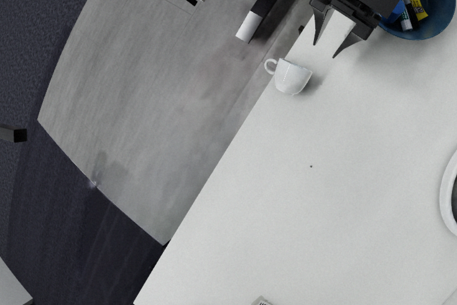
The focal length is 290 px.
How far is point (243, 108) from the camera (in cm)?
140.0
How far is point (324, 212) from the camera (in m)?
0.51
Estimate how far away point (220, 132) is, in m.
1.42
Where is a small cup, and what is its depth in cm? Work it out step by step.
Position in the image: (291, 76)
Edge pixels: (264, 65), (305, 85)
Size in pixels = √((305 − 264)² + (85 − 65)²) = 46 px
Physical size ≈ 7.7 cm
Depth = focal length × physical size / size in pixels = 290 × 7.7 / 46 = 48.5 cm
